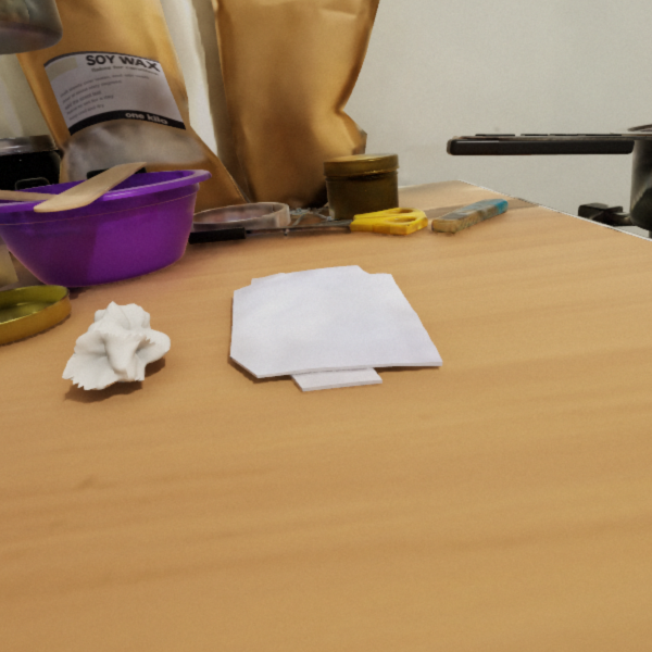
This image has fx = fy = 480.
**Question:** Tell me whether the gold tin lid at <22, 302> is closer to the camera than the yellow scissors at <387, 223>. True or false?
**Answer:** True

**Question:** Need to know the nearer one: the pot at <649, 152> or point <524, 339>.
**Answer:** Point <524, 339>

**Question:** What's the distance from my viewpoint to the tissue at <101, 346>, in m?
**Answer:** Approximately 0.170 m

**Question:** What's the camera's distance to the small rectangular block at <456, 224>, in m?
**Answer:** Approximately 0.335 m

